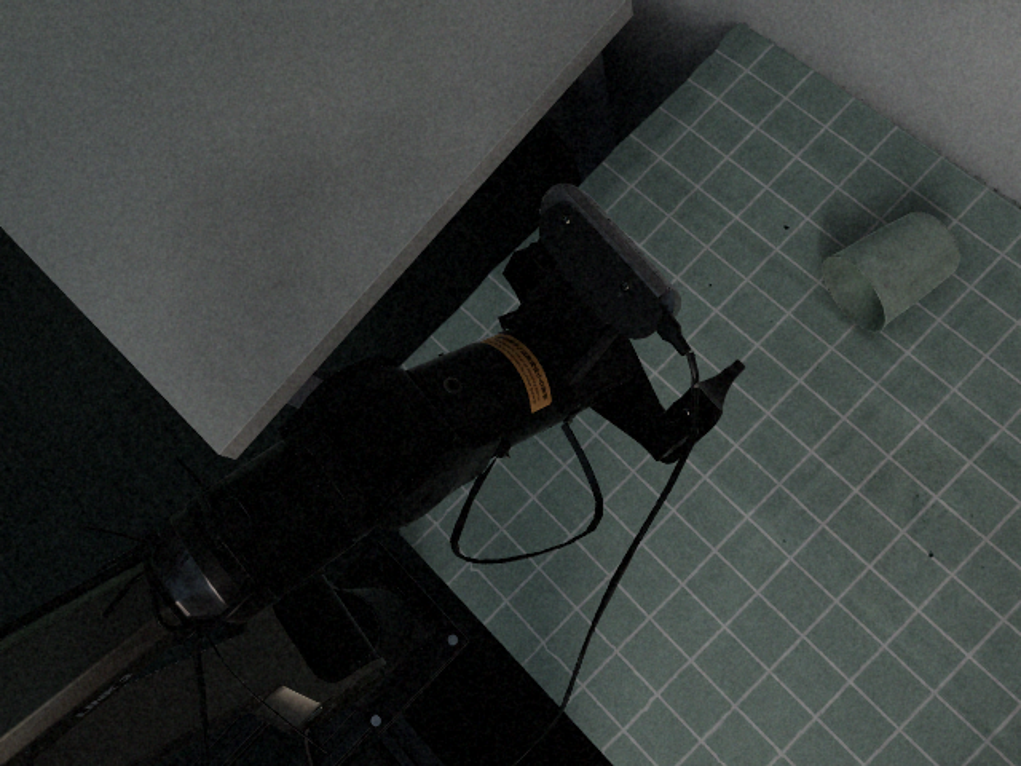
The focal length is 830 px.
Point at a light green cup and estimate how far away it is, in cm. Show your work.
Pixel: (854, 273)
Edge pixels: (868, 235), (918, 300)
Size in pixels = √((918 - 868)² + (300 - 235)²) = 82 px
Physical size ≈ 6.6 cm
Depth = focal length · physical size / size in pixels = 830 · 6.6 / 82 = 66.8 cm
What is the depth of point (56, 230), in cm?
89.1
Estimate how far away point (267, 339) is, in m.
0.809
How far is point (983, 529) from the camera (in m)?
0.664
